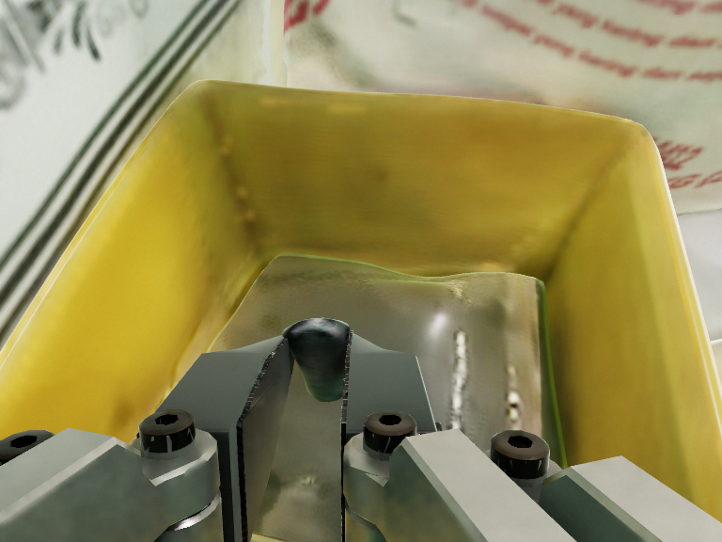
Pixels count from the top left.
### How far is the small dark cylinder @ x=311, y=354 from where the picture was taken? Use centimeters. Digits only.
11

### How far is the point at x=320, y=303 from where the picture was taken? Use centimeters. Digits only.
19

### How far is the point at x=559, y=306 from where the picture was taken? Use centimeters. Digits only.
20

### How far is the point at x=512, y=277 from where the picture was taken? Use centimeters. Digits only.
20

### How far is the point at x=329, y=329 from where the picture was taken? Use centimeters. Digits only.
11

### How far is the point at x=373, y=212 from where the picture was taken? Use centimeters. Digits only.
21

